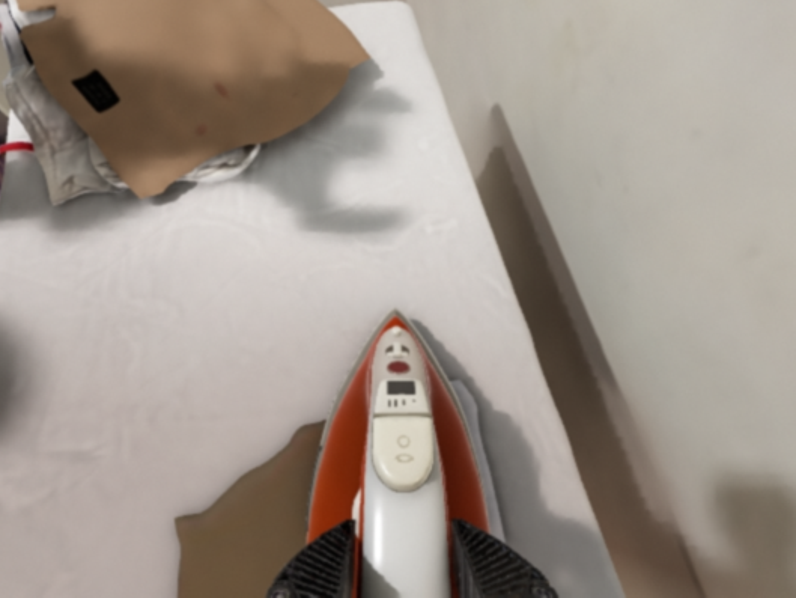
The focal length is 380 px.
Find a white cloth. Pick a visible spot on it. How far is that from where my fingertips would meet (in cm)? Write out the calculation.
Where the fingertips would meet: at (403, 544), depth ≈ 17.5 cm
White cloth: at (209, 172), depth ≈ 36.6 cm
Ahead = object depth - fingertip depth = 36.6 - 17.5 = 19.1 cm
Right of the fingertips ≈ -17.6 cm
Down from the fingertips ≈ -23.4 cm
Straight-line distance = √(ahead² + right² + down²) = √(19.1² + (-17.6)² + (-23.4)²) = 35.0 cm
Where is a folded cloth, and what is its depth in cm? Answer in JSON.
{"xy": [18, 57], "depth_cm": 34.4}
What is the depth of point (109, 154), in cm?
34.8
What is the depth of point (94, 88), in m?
0.337
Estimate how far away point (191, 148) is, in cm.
36.0
